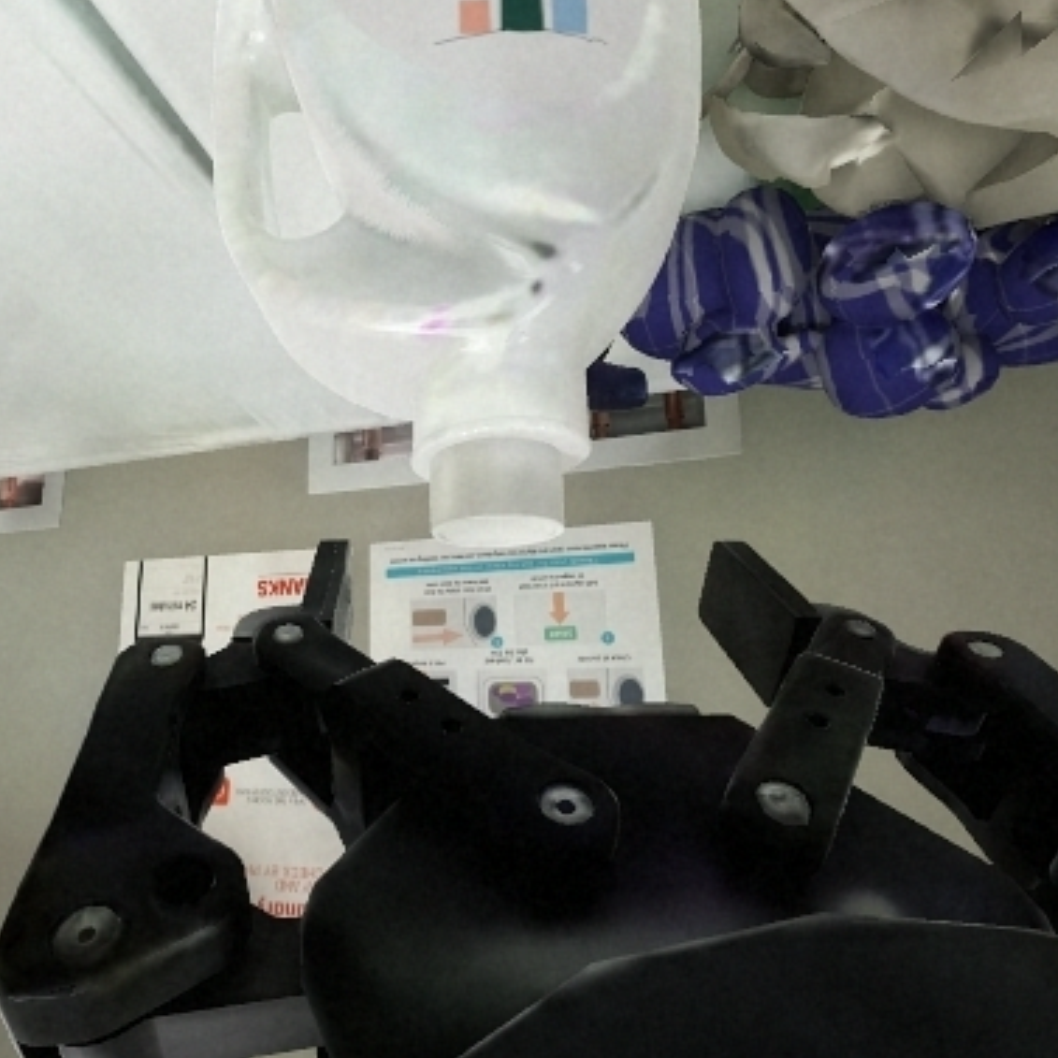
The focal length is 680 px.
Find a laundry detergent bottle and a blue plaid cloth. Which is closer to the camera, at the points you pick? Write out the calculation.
Laundry detergent bottle: pixel (498, 65), depth ~ 20.9 cm
Blue plaid cloth: pixel (983, 310), depth ~ 43.9 cm
Comparison: 20.9 < 43.9
Closer: laundry detergent bottle
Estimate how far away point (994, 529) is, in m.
0.810
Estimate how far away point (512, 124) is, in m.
0.206
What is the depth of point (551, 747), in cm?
9.4
